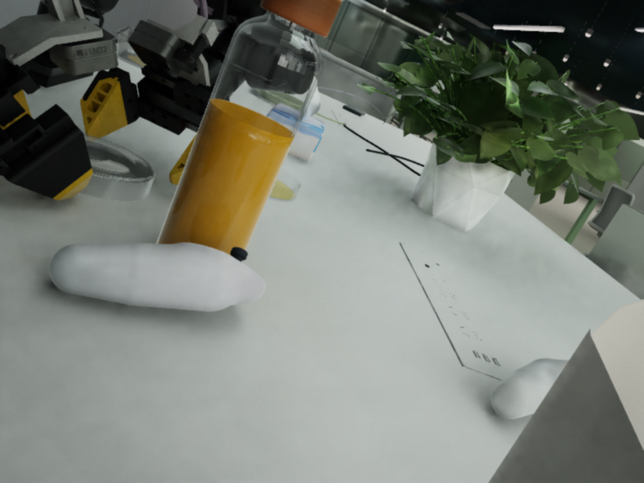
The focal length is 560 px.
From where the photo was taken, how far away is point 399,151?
1.676 m

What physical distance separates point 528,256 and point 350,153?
443 mm

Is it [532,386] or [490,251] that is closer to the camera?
[532,386]

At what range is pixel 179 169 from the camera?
529 millimetres

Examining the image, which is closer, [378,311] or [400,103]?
[378,311]

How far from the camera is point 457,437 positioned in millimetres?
376

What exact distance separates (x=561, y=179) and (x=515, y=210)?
71.2cm

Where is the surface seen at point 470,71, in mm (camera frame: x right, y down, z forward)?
(240, -275, 910)

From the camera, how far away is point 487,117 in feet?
2.897

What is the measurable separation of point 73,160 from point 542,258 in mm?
927

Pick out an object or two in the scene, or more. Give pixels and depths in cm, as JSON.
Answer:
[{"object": "white hand controller", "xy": [228, 277], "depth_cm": 34.9}, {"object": "green potted plant", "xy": [472, 126], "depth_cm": 81.0}]

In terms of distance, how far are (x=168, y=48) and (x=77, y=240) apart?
0.204 metres

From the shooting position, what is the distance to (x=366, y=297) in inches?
20.88

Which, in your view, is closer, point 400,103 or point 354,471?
point 354,471

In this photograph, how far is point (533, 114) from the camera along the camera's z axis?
832 mm

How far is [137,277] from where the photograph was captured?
328 millimetres

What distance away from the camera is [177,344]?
1.101 ft

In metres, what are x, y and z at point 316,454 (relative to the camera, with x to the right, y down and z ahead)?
(-0.003, 0.114, 0.300)
